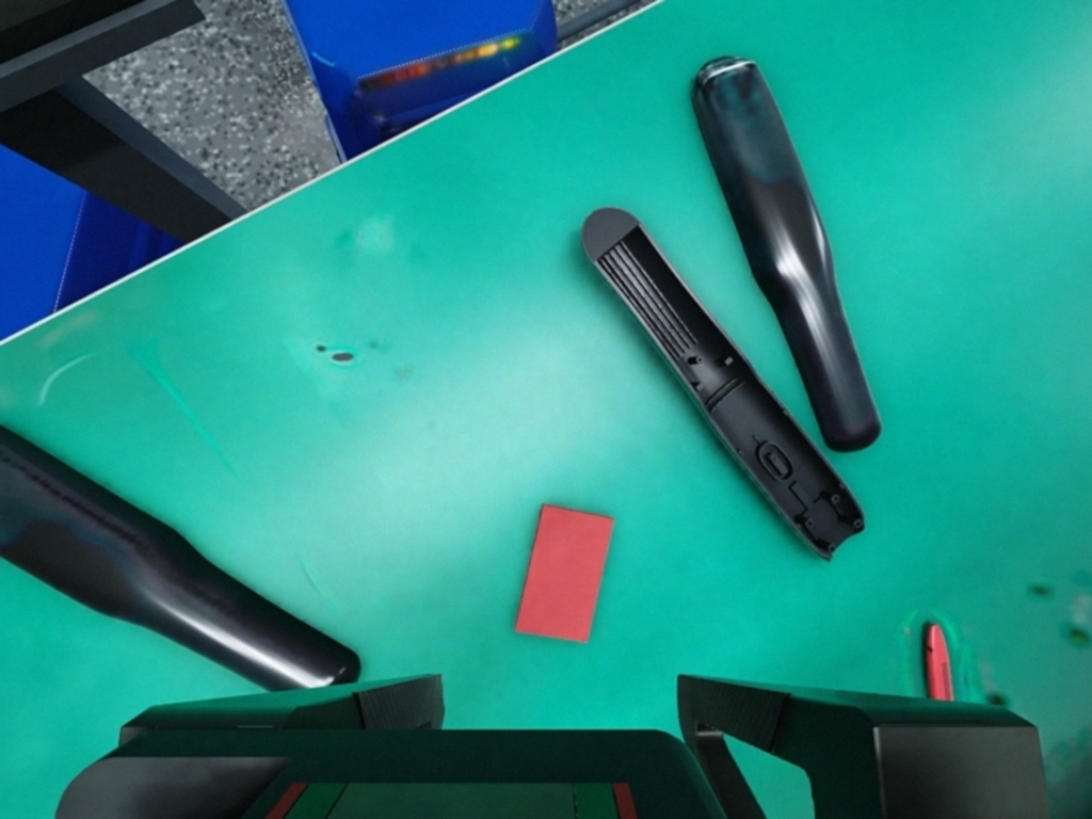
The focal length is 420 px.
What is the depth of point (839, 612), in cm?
24.9
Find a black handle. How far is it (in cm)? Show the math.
Location: (805, 279)
Edges: (717, 57), (862, 449)
Size in the image = √((862 - 717)² + (449 - 57)²) = 418 px
Physical size ≈ 22.7 cm
Depth = focal length × physical size / size in the image = 420 × 22.7 / 418 = 22.8 cm
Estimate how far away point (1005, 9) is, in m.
0.26
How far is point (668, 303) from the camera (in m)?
0.23
